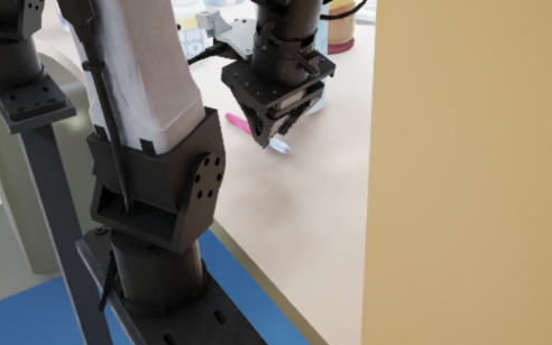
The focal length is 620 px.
- measured depth of pixel (106,255) (centimetres): 51.7
- pixel (135,119) / the pen seen at (237,122) distance (centimetres): 35.2
- measured depth of pixel (40,66) (centimetres): 81.0
- camera-to-pen seen at (237,122) distance (centimetres): 72.8
- range pixel (31,174) to pixel (7,91) (centimetres): 14.3
- pixel (31,174) or pixel (319,40) farther away: pixel (31,174)
- pixel (7,91) z distance from camera (centimetres): 78.0
